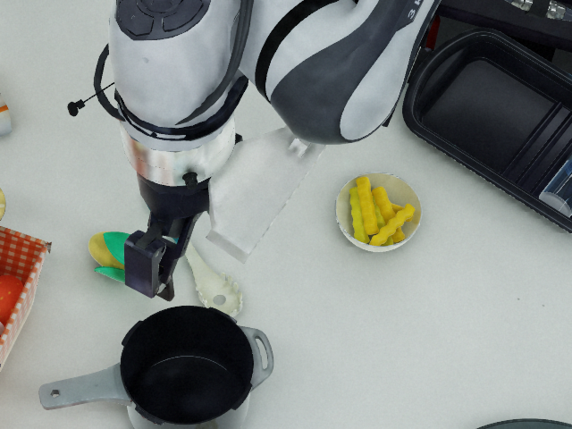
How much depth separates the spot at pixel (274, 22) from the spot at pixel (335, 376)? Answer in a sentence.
That's about 0.35 meters.
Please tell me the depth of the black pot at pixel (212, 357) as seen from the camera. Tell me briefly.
About 1.60 meters from the camera.
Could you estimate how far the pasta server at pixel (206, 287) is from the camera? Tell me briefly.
Depth: 1.64 meters.
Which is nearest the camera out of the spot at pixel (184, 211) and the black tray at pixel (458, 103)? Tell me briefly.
Closer: the spot at pixel (184, 211)
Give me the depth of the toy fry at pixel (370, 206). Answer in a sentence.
The camera is 1.66 meters from the toy fry at pixel (370, 206).
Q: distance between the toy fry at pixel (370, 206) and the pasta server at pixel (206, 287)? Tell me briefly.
Around 0.17 meters, point to point.
